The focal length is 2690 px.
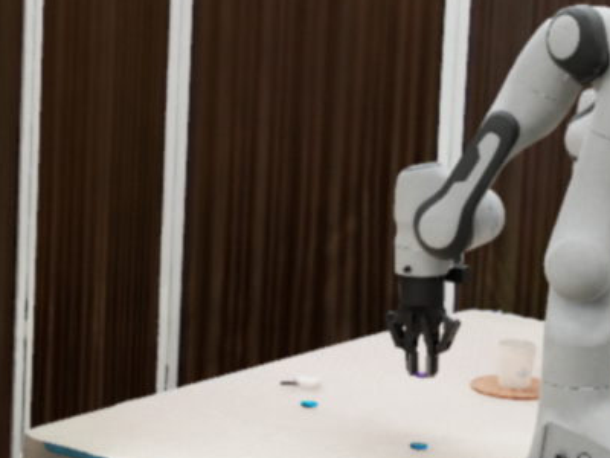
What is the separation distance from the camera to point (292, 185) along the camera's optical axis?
17.761ft

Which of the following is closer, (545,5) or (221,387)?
(221,387)

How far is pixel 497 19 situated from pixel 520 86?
1.214 meters

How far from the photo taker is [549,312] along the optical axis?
4152 mm

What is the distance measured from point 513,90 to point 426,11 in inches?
46.70

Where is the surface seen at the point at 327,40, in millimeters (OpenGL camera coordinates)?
(44, 375, -5362)

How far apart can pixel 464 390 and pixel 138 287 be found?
34.70 inches

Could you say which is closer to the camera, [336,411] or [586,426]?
[586,426]

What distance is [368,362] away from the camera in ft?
16.066

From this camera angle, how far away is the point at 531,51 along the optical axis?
13.690 feet

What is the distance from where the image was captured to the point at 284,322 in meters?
5.466

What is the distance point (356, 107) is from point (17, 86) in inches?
32.62

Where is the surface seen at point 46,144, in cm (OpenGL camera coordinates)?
(-47.5, 15.6, -494.7)

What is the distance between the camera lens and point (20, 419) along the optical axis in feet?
16.296

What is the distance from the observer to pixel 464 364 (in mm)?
4921

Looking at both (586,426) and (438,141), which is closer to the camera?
(586,426)

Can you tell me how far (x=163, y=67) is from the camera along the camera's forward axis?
17.476ft
